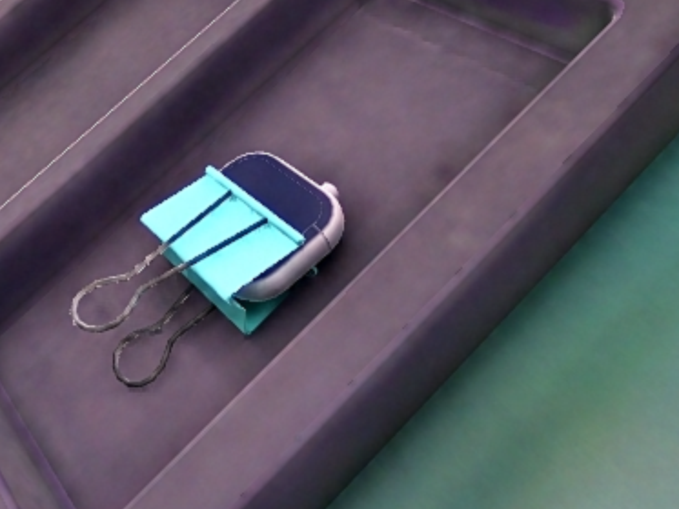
> distance from the cyan binder clip seen at <206, 253> to the spot at <146, 108>?
(a) 6.0 centimetres
(b) 12.2 centimetres
a
> Is the spot at <48, 273> in front of the cyan binder clip seen at <206, 253>, as seen from the camera?
(a) Yes
(b) No
b
> Would the spot at <39, 351> be more than 9 centimetres from the camera in this shot?
(a) Yes
(b) No
a
> Checking: how far is the spot at <658, 28> from my camera right now?
(a) 5.5 centimetres
(b) 18.3 centimetres
(c) 10.1 centimetres
b
> Which sits further from the lens, the spot at <155, 33> or the spot at <614, 117>?
(a) the spot at <155, 33>
(b) the spot at <614, 117>
a
> Depth estimate for the spot at <146, 108>, please.
(a) 22.2 centimetres
(b) 35.8 centimetres
(c) 8.6 centimetres
(d) 13.8 centimetres
a
> How far is the spot at <39, 351> from the spot at <155, 33>?
(a) 25.7 centimetres
(b) 13.8 centimetres
b
> Give the depth of the spot at <627, 406> relative to the camera.
(a) 45.9 centimetres
(b) 27.8 centimetres
(c) 16.8 centimetres
c
